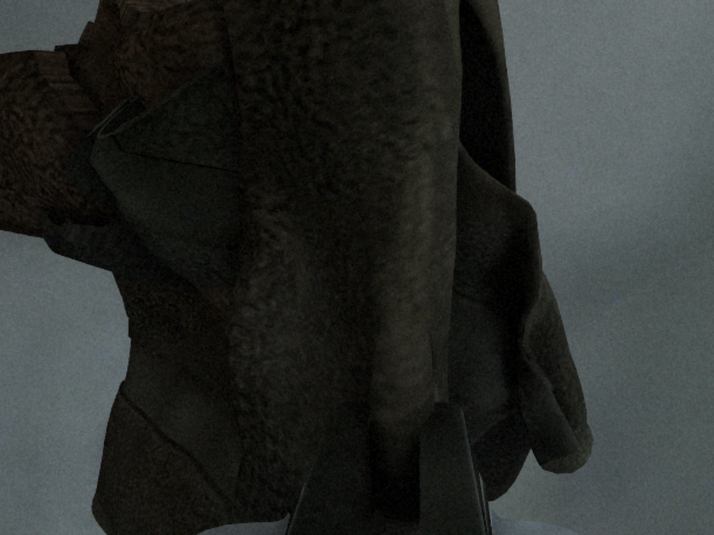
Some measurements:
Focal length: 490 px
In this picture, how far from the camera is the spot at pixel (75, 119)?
173 millimetres.
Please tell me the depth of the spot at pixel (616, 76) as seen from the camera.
631 millimetres.
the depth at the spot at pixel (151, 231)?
159 millimetres.
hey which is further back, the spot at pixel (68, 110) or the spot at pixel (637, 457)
The spot at pixel (637, 457).
